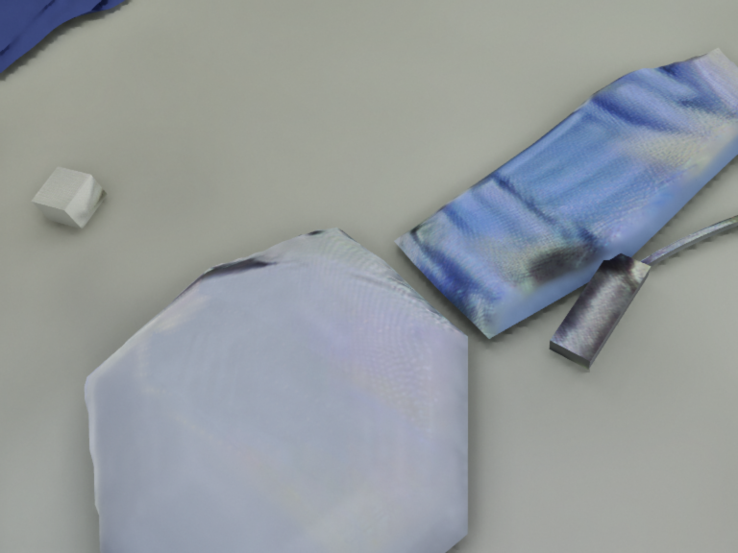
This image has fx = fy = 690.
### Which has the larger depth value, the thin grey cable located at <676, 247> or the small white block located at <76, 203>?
The small white block

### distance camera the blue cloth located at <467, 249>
36.4 centimeters

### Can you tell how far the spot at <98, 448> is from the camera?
32.8 centimeters

